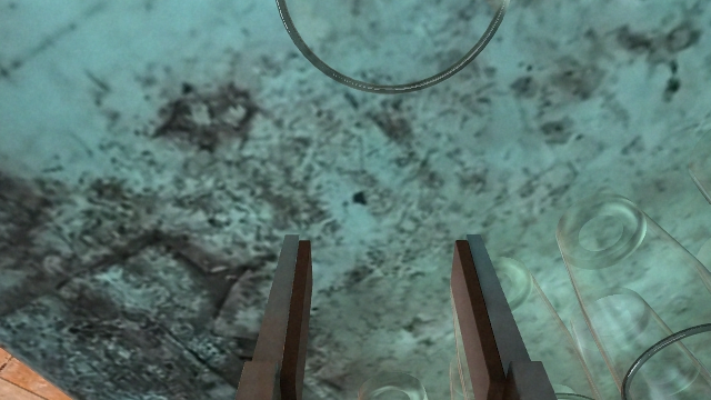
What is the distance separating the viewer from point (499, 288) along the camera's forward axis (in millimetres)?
133

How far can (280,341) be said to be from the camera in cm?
11.9

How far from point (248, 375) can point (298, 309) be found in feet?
0.081

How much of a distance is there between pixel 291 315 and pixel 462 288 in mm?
42

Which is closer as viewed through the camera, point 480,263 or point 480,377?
point 480,377

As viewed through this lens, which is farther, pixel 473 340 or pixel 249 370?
pixel 473 340

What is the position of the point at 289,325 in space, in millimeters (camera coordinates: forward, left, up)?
(124, 14, -27)

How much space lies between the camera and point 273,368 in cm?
10.7

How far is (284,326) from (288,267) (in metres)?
0.020

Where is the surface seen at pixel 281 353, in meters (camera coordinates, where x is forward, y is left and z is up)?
(0.116, 0.015, -0.031)

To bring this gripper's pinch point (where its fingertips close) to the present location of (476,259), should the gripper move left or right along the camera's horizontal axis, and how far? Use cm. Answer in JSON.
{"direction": "right", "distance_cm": 2.3}

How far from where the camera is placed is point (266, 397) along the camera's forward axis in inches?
3.99

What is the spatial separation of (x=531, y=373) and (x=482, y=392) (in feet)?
0.051

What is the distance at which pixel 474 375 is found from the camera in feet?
0.411

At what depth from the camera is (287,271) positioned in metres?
0.138

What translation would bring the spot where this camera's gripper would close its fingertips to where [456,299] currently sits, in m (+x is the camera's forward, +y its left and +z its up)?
(-0.005, -0.019, -0.009)

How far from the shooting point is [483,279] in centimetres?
13.6

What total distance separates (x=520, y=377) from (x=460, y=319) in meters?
0.038

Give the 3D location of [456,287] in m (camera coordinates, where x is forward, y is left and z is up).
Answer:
(0.149, -0.026, -0.023)

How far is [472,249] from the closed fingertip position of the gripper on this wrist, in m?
0.024

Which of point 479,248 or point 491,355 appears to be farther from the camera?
point 479,248

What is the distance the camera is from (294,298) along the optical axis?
0.131 m

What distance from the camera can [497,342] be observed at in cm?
11.9
